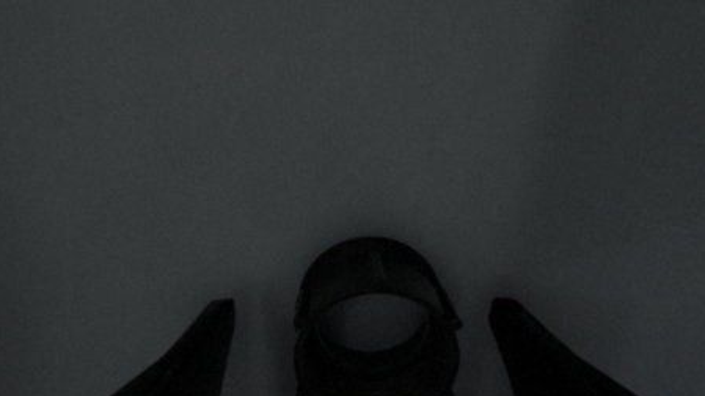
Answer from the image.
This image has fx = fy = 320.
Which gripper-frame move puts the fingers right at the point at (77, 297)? Left 116 mm, up 1 mm, forward 21 mm
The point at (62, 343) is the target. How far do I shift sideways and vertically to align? Left 127 mm, down 21 mm
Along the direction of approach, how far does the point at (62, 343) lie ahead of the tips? 22 mm
